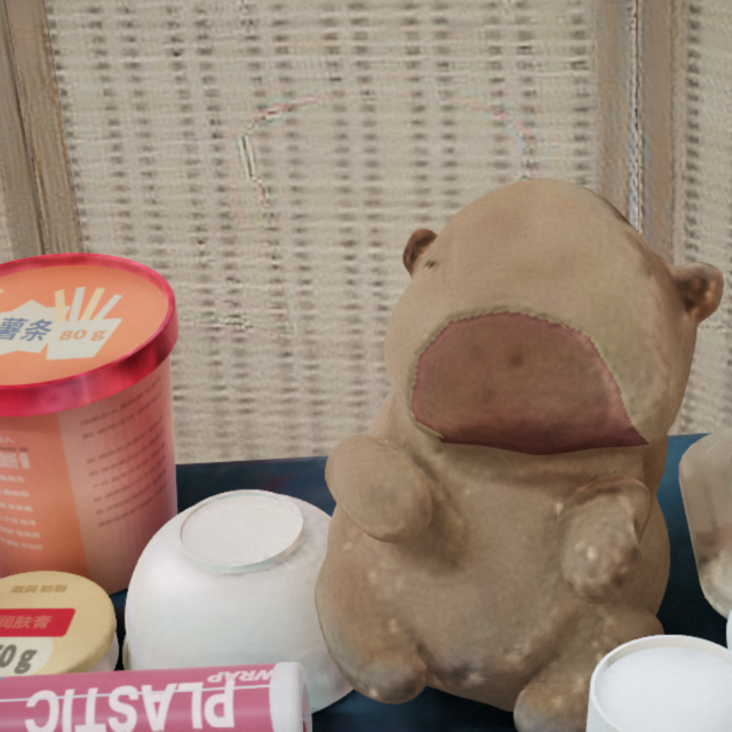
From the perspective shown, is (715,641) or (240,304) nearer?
(715,641)

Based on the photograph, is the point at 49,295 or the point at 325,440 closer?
the point at 49,295

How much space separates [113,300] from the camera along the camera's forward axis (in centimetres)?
79.0

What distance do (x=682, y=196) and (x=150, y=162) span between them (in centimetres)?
42.1

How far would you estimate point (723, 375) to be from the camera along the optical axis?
1406mm

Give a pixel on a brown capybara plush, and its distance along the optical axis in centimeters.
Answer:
(468, 498), 65.5 centimeters

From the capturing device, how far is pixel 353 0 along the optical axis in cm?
136.1

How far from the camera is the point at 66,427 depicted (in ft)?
2.44

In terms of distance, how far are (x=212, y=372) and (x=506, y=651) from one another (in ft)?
2.97

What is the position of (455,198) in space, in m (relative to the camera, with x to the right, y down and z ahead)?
(0.070, -0.130, 1.421)

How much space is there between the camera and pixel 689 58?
131.0 centimetres

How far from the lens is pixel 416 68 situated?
54.17 inches

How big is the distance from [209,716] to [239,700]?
0.040 feet

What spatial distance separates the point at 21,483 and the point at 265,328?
2.495 feet

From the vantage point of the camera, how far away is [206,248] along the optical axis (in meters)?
1.49

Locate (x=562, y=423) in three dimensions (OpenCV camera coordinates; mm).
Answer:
(66, 19, 616)

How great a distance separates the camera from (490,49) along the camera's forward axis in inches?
53.43
